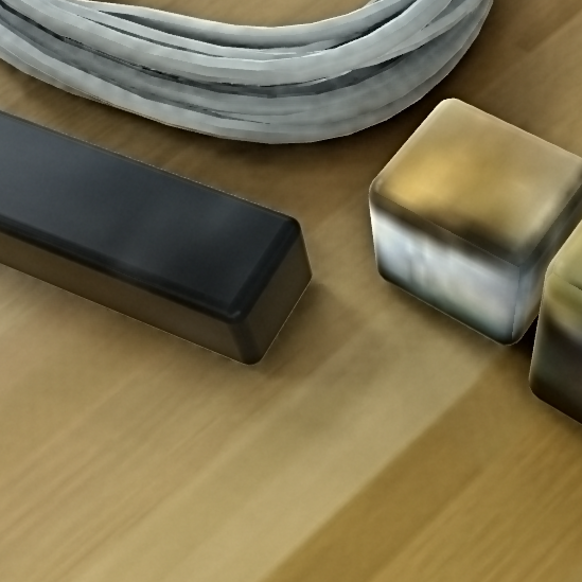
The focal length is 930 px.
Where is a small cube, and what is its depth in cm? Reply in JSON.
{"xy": [477, 208], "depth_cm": 16.6}
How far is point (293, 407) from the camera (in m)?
0.183
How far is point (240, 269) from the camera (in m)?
0.173
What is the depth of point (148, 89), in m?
0.206
